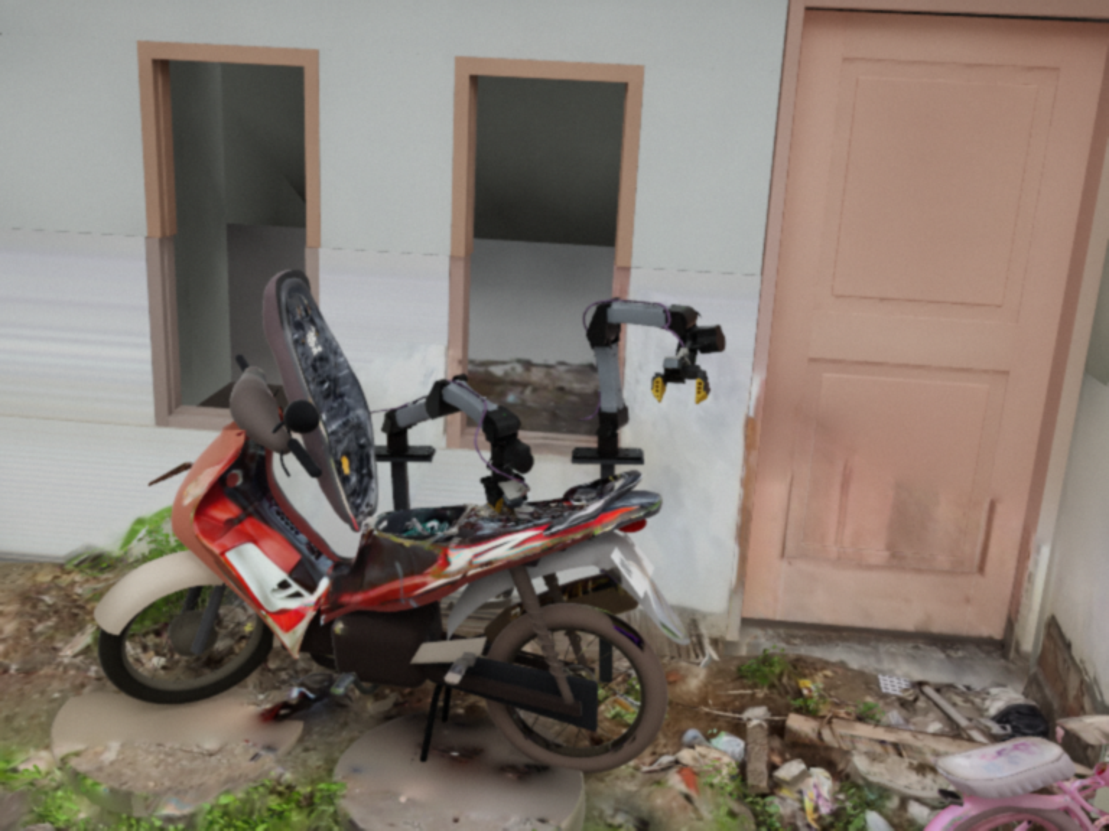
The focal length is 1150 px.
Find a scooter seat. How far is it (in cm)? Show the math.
Location: (296, 342)
Endpoints: (280, 272), (368, 516)
Size in pixels = sqrt((368 - 280)^2 + (516 - 272)^2) = 259 px
Real size ≈ 69.8 cm
Distance from the camera = focal length * real size / size in pixels = 1150 * 69.8 / 259 = 309.9 cm
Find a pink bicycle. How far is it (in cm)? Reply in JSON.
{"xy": [975, 771], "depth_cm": 255.7}
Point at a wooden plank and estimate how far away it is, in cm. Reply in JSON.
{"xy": [838, 732], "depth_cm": 331.6}
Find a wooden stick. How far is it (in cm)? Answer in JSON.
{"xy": [972, 735], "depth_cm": 339.3}
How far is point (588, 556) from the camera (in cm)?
293.2
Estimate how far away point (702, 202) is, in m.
3.393
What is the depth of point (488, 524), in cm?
295.4
